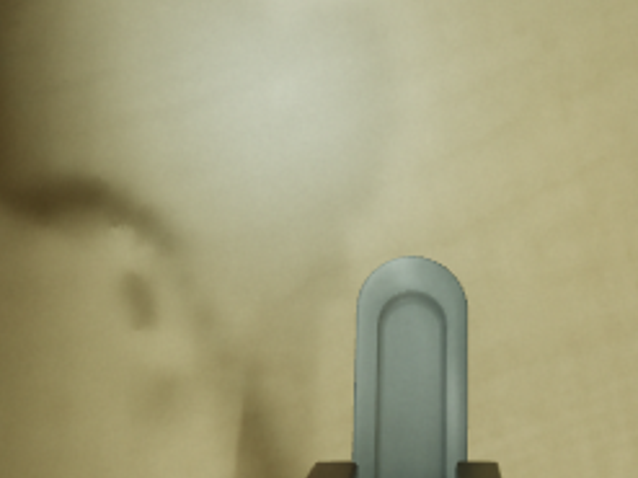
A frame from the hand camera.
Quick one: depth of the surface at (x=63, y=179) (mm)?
Looks like 222 millimetres.
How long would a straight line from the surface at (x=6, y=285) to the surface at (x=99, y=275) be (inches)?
Roughly 1 inch.
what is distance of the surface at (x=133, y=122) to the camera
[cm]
It's 23 centimetres away.
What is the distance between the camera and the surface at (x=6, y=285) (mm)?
It's roughly 216 millimetres from the lens.
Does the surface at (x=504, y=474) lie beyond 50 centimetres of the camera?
Nope
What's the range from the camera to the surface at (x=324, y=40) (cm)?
Around 23 centimetres.
